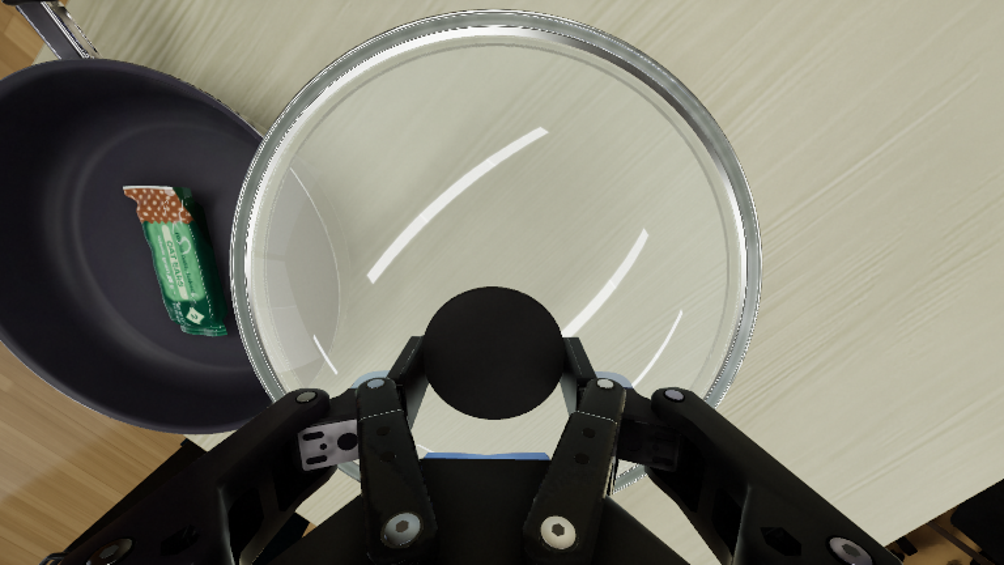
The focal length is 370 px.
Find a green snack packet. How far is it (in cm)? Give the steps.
Location: (200, 301)
Endpoints: (158, 185), (212, 335)
Size in the image = sqrt((212 - 158)**2 + (335 - 185)**2) = 159 px
Physical size ~ 12.8 cm
Depth = focal length * physical size / size in the image = 370 * 12.8 / 159 = 29.8 cm
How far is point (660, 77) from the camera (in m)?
0.17
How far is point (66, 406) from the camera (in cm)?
121.0
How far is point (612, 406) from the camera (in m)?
0.10
